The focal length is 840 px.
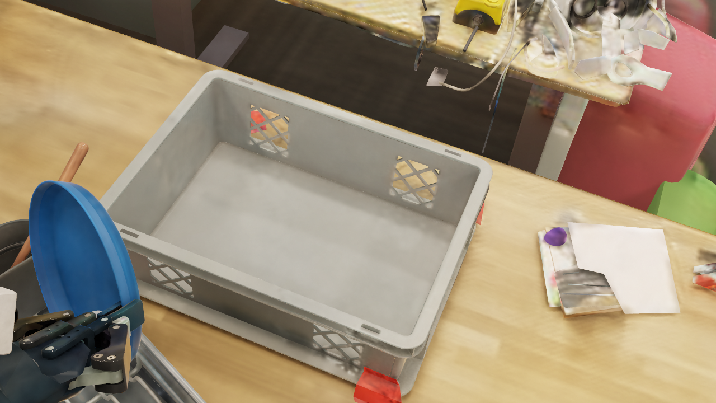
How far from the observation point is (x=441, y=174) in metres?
1.07

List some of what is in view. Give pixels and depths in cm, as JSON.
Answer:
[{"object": "brown wooden utensil", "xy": [76, 153], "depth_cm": 86.1}, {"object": "blue plate", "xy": [70, 228], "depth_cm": 77.1}, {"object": "white paper sheet", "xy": [626, 267], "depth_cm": 108.3}, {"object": "grey bin", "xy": [367, 280], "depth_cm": 105.4}]

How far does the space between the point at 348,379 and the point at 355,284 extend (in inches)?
5.48

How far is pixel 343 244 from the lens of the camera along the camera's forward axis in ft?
3.57

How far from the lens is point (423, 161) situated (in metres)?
1.06

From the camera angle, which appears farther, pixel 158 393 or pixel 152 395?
pixel 158 393

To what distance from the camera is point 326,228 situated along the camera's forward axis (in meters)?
1.10

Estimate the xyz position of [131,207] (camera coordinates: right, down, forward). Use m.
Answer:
(-0.269, 0.008, 0.998)

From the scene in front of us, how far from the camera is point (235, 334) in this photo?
97.8cm

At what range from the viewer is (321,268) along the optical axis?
106.0 cm

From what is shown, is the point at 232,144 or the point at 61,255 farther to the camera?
the point at 232,144

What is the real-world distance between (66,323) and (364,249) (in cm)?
50.6

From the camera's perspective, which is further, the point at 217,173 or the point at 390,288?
the point at 217,173

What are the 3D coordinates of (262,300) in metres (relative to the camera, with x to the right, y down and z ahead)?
(-0.103, 0.106, 0.906)

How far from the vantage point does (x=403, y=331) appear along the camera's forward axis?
101.0 centimetres

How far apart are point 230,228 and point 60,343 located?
49.1 centimetres

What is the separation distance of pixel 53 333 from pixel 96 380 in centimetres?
5.9

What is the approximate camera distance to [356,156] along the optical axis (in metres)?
1.10
